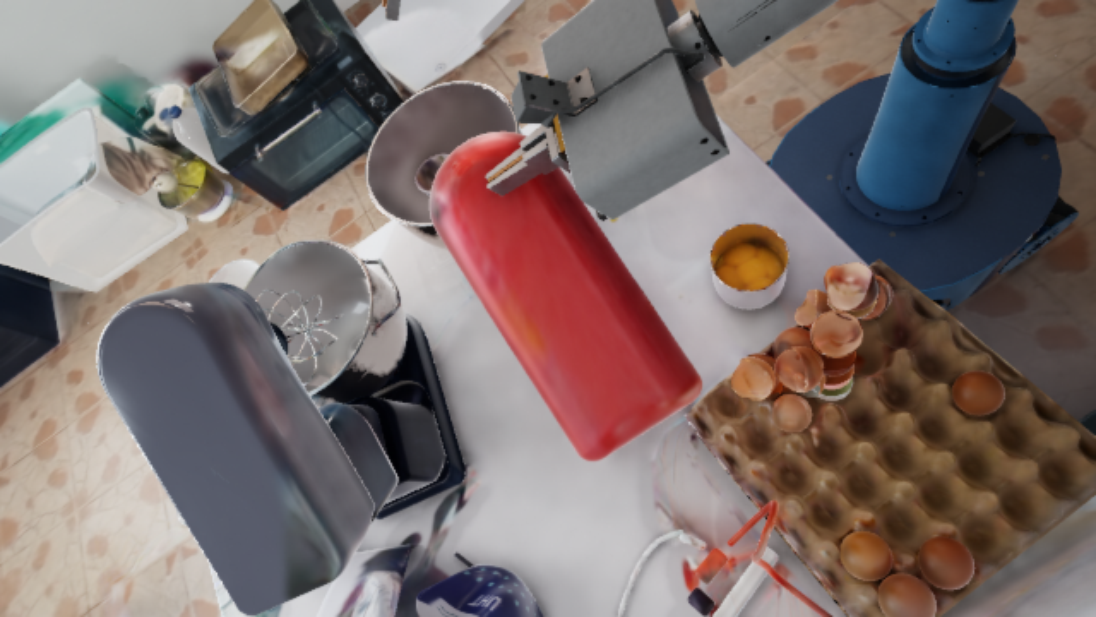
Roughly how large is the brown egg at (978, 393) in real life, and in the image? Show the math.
Real size ≈ 4.3 cm
Edges: (978, 370), (978, 414)
Size in the image = 414 − 370 = 44 px
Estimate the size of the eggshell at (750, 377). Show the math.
Real size ≈ 4.3 cm
Edges: (735, 370), (773, 388)
Size in the image = √((773 − 735)² + (388 − 370)²) = 42 px
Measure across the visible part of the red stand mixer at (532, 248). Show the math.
Real size ≈ 27.5 cm
Edges: (464, 142), (648, 429)
Size in the image = √((648 − 464)² + (429 − 142)²) = 341 px
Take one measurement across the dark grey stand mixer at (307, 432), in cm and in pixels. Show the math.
Real size ≈ 26.9 cm
Edges: (216, 282), (367, 530)
Size in the image = √((367 − 216)² + (530 − 282)²) = 290 px
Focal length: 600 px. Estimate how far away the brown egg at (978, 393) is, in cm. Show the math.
Depth = focal length × real size ÷ size in the image = 600 × 4.3 ÷ 44 = 58.6 cm
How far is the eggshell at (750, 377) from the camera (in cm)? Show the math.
Depth = focal length × real size ÷ size in the image = 600 × 4.3 ÷ 42 = 61.4 cm
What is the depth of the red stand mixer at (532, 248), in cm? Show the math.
Depth = focal length × real size ÷ size in the image = 600 × 27.5 ÷ 341 = 48.4 cm
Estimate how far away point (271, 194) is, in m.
2.075
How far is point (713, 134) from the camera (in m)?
0.339
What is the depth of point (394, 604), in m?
0.689
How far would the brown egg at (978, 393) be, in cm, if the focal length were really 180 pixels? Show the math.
Depth = focal length × real size ÷ size in the image = 180 × 4.3 ÷ 44 = 17.6 cm
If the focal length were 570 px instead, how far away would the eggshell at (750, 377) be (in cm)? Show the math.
Depth = focal length × real size ÷ size in the image = 570 × 4.3 ÷ 42 = 58.4 cm
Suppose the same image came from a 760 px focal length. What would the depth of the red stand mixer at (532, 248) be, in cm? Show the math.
Depth = focal length × real size ÷ size in the image = 760 × 27.5 ÷ 341 = 61.3 cm
